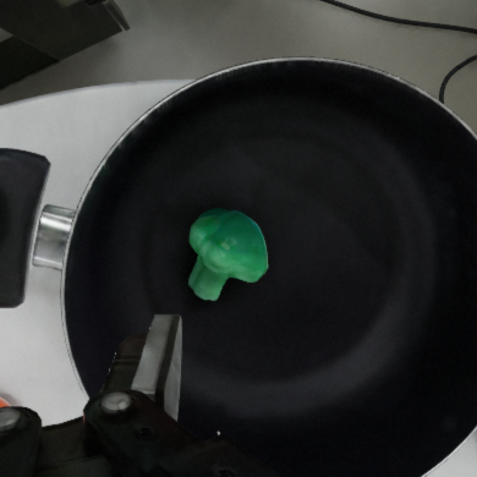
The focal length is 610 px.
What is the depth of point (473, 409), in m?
0.34
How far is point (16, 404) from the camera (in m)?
0.43
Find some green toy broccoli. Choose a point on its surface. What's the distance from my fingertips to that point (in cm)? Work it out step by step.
Where the fingertips would meet: pixel (343, 329), depth ≈ 16.6 cm
Green toy broccoli: pixel (228, 246), depth ≈ 36.4 cm
Forward = object depth − fingertip depth = 36.4 − 16.6 = 19.8 cm
Right of the fingertips ≈ -2.7 cm
Down from the fingertips ≈ -1.2 cm
Distance = √(forward² + right² + down²) = √(19.8² + (-2.7)² + (-1.2)²) = 20.0 cm
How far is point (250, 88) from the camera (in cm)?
38.3
